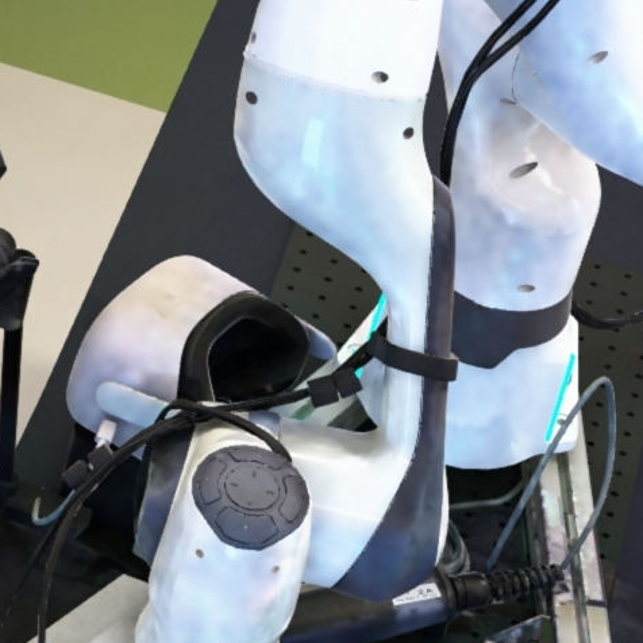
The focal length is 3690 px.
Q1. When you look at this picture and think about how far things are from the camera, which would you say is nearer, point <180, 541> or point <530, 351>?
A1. point <180, 541>

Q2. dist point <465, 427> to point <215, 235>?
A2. ~0.35 meters

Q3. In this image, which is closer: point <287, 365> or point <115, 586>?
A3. point <115, 586>

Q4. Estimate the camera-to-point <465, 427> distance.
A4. ~2.66 meters

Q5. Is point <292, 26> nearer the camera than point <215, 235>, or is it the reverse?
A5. point <292, 26>

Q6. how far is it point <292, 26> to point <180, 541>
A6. ~0.30 meters

